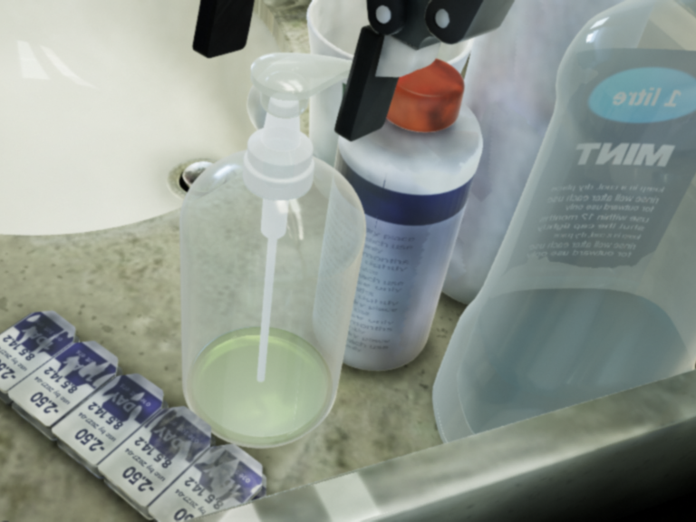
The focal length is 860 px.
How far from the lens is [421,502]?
297mm

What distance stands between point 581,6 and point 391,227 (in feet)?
0.384

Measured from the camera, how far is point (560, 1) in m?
0.347

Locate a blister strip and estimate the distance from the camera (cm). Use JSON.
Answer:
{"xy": [176, 439], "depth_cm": 37.7}

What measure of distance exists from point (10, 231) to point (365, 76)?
0.483 meters

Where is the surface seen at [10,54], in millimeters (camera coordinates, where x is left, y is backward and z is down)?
(307, -788, -188)

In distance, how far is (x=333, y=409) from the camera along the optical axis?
415 mm

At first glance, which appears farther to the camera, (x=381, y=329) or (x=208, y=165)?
(x=208, y=165)

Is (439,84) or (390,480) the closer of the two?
(390,480)

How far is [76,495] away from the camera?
1.204 feet

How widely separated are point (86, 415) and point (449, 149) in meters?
0.196

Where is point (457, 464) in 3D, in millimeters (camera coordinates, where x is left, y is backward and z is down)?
(-39, -309, 73)

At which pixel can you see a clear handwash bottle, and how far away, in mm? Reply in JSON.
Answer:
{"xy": [233, 256], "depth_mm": 311}

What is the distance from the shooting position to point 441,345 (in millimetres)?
452

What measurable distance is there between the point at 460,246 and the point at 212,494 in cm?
17.9

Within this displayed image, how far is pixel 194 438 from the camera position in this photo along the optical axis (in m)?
0.378

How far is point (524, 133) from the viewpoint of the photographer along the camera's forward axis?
392 millimetres

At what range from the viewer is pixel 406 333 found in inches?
16.38
